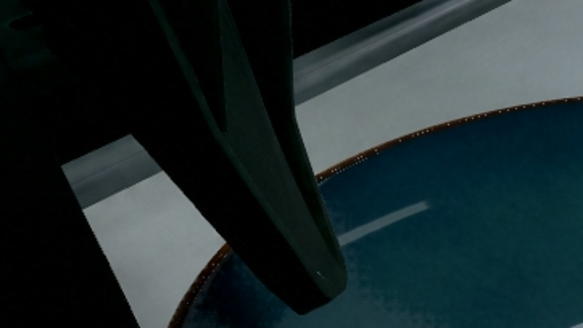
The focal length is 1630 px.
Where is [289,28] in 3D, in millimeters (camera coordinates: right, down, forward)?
(0, -21, 257)

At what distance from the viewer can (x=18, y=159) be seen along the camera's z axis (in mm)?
267

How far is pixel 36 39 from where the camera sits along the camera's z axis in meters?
0.370

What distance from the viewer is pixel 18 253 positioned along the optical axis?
0.254 metres

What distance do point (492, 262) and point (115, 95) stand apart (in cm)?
11.2

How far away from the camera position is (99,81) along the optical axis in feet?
0.723

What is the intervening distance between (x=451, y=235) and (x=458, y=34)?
14.4 centimetres

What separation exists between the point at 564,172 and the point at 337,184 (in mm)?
51

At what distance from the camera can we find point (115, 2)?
0.212 m

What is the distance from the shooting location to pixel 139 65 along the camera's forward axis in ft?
0.717

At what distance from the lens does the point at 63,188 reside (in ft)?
0.897

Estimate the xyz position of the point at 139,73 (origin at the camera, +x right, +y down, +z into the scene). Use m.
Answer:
(-0.020, -0.012, 0.219)

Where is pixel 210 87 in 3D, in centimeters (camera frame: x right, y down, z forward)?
(-1.2, -1.1, 23.7)

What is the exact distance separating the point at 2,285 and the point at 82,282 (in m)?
0.021

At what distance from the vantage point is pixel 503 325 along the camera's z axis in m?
0.300

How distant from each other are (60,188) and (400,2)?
0.220 metres

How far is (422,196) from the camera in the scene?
316mm

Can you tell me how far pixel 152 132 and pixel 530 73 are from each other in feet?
0.710
